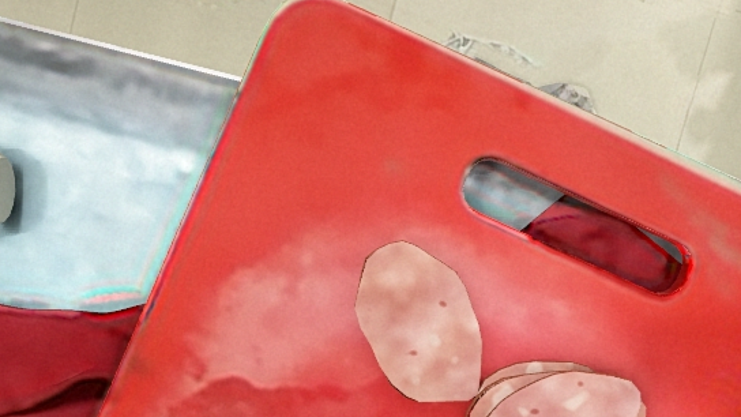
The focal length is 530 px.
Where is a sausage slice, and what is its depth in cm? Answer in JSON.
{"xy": [432, 363], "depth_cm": 19.2}
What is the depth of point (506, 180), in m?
0.20
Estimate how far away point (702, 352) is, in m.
0.20
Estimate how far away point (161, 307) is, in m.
0.19
